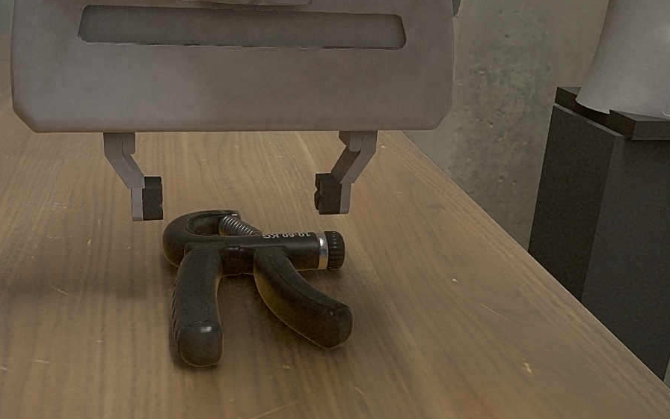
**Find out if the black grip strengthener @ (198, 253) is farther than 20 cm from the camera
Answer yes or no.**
yes

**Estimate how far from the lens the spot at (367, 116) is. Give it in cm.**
34.8 cm

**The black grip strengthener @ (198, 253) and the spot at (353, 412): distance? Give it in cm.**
13.3 cm

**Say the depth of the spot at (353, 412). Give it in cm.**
30.6 cm

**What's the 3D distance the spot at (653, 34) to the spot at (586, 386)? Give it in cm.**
56.6 cm

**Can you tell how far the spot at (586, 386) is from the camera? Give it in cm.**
33.6 cm

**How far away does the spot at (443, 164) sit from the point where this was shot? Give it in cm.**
144.6 cm

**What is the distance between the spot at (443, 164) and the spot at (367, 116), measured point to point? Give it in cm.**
111.7 cm

